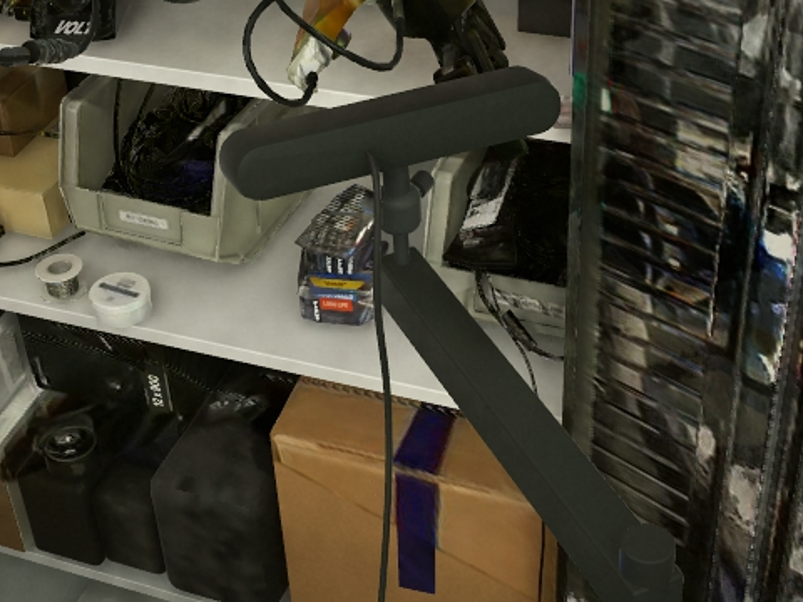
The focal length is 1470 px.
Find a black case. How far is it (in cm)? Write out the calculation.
Location: (106, 514)
Edges: (82, 426), (94, 564)
Span in the image = sqrt((94 - 82)^2 + (564 - 426)^2) = 139 px
Actual span ≈ 18.0 cm
Distance = focal length * actual span / span in the image = 1470 * 18.0 / 139 = 190.4 cm
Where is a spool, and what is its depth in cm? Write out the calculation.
Location: (66, 276)
Edges: (55, 254), (66, 302)
Span in the image = sqrt((66 - 55)^2 + (302 - 254)^2) = 49 px
Actual span ≈ 5.5 cm
Distance = focal length * actual span / span in the image = 1470 * 5.5 / 49 = 165.0 cm
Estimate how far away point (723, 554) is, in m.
1.252
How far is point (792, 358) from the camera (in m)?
1.106
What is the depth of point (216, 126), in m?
1.644
